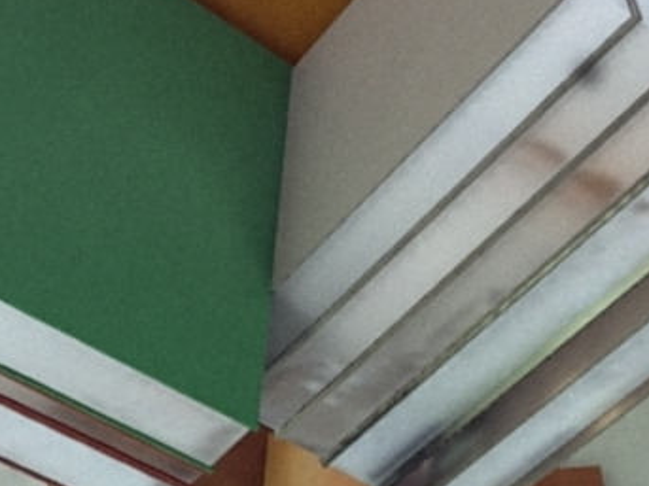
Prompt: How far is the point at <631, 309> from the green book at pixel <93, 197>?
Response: 199 mm.

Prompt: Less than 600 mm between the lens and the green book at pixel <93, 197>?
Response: Yep.

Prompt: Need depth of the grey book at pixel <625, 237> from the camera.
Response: 453 mm.

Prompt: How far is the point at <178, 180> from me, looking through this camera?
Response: 481 mm.

